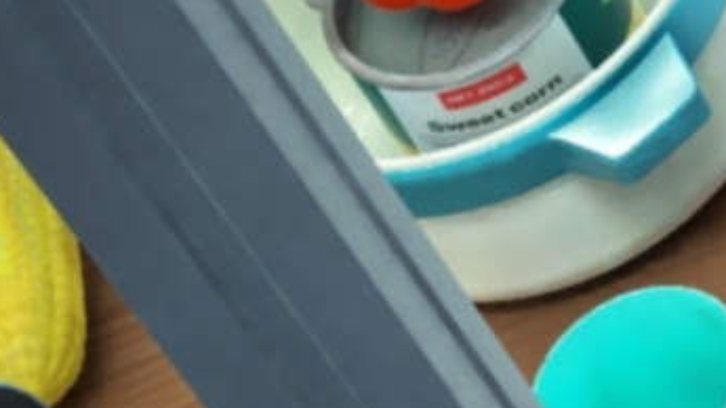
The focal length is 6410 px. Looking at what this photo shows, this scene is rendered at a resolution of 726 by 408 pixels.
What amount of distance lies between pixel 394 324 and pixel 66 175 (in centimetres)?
5.5

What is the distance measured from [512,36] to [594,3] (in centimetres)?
2.0

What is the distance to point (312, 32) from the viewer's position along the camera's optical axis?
1498 mm

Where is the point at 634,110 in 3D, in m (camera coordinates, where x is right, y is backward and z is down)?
(0.059, -1.393, -0.020)

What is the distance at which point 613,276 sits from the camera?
1.443m

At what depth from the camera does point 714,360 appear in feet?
4.443

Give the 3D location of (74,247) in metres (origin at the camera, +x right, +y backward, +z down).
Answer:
(-0.067, -1.500, 0.010)

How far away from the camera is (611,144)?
1.390m

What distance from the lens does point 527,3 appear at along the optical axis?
1.434m

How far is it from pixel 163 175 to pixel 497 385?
0.083m

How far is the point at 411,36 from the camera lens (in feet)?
4.733

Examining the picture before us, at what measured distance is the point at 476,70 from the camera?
1416 millimetres

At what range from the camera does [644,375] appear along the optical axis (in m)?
1.360

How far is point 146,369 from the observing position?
1.487 meters

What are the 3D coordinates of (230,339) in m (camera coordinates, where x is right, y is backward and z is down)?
(-0.018, -0.853, 0.018)
